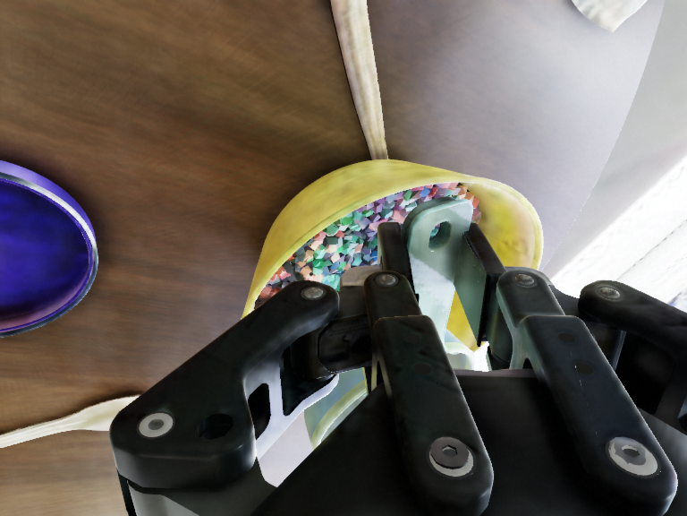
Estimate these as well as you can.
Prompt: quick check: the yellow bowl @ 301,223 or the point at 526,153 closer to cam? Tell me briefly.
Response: The yellow bowl @ 301,223.

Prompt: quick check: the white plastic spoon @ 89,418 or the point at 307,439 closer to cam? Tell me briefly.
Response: The white plastic spoon @ 89,418.

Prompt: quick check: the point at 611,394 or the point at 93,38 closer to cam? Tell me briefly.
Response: The point at 611,394.

